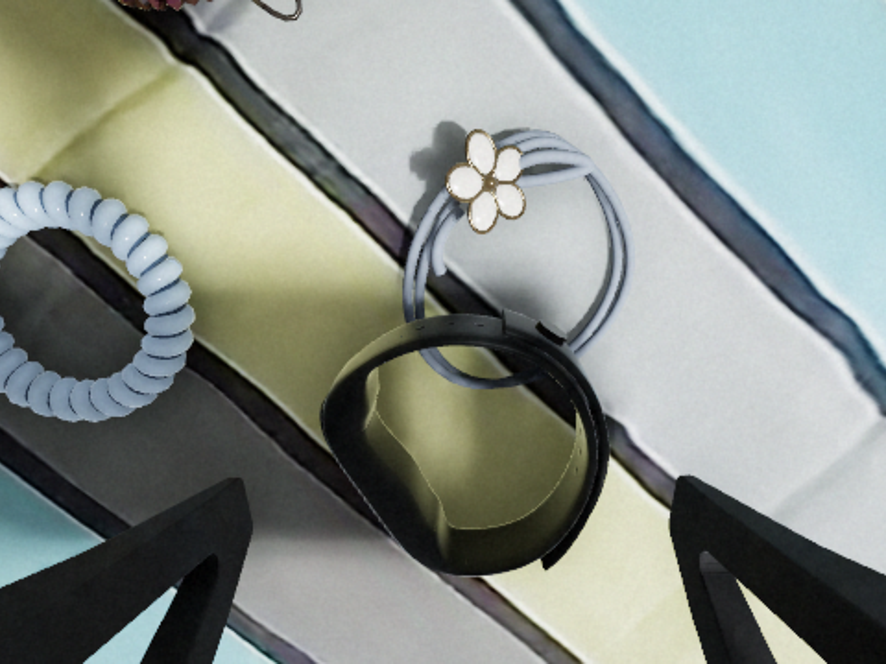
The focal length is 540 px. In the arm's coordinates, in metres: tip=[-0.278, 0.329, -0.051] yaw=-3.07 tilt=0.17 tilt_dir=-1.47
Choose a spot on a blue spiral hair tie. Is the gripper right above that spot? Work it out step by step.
Blue spiral hair tie: at (4, 211)
Spot straight below the gripper: (463, 452)
Error right in the image: about -0.091 m
Error up in the image: about 0.059 m
Image right, in the arm's axes = (cos(yaw), sin(yaw)) = (cos(-3.07), sin(-3.07)) = (-0.997, -0.072)
Image up, in the arm's axes = (-sin(yaw), cos(yaw)) = (0.072, -0.997)
Move = error right * image right + error up * image up = -0.091 * (-0.997, -0.072) + 0.059 * (0.072, -0.997) = (0.095, -0.052) m
Target = tip + move = (-0.278, 0.329) + (0.095, -0.052) = (-0.183, 0.277) m
Distance to move = sqrt(0.095^2 + (-0.052)^2) = 0.108 m
Lined up (within 0.02 m)? 0.108 >= 0.02, so no
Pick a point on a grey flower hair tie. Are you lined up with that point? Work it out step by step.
Grey flower hair tie: at (478, 177)
Spot straight below the gripper: (463, 452)
Error right in the image: about 0.004 m
Error up in the image: about 0.065 m
Image right, in the arm's axes = (cos(yaw), sin(yaw)) = (cos(-3.07), sin(-3.07)) = (-0.997, -0.072)
Image up, in the arm's axes = (-sin(yaw), cos(yaw)) = (0.072, -0.997)
Move = error right * image right + error up * image up = 0.004 * (-0.997, -0.072) + 0.065 * (0.072, -0.997) = (0.001, -0.065) m
Target = tip + move = (-0.278, 0.329) + (0.001, -0.065) = (-0.277, 0.264) m
Distance to move = sqrt(0.001^2 + (-0.065)^2) = 0.065 m
Lined up (within 0.02 m)? 0.065 >= 0.02, so no
